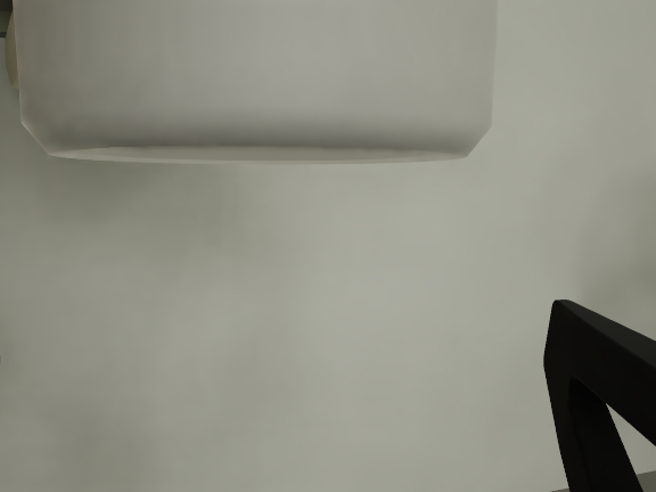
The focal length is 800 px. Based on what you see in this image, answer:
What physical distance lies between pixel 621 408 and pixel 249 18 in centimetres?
7.2

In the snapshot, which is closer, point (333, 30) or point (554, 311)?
point (333, 30)

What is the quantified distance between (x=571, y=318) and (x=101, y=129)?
7.8cm

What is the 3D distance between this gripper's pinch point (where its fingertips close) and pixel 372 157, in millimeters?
44

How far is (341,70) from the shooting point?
0.349 feet

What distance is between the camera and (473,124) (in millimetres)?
125

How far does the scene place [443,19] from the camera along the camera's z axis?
0.376 ft

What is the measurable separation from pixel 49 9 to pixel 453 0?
5.8 cm

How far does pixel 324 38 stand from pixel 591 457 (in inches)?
2.96

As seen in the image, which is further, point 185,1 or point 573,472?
point 573,472

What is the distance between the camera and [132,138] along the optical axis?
0.11m

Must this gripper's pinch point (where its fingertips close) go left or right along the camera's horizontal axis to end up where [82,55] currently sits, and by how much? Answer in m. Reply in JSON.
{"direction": "left", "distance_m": 0.024}

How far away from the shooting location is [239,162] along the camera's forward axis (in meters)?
0.18

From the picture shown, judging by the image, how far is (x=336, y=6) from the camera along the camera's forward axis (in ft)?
0.34

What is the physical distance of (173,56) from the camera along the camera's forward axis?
0.10 m

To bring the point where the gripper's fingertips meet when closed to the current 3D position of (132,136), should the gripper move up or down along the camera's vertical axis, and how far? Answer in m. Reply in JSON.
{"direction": "up", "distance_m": 0.030}

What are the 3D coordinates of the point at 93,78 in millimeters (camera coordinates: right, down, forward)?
(-32, -23, 109)

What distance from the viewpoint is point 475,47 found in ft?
0.40

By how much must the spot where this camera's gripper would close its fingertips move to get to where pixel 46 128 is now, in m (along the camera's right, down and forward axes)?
(-0.032, -0.033, -0.022)

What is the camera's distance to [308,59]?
0.345 ft

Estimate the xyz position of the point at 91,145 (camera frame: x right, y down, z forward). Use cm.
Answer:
(-3.4, -1.5, 11.6)

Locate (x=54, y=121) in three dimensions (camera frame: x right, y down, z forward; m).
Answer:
(-0.040, -0.018, 0.117)

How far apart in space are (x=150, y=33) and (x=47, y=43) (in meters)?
0.02
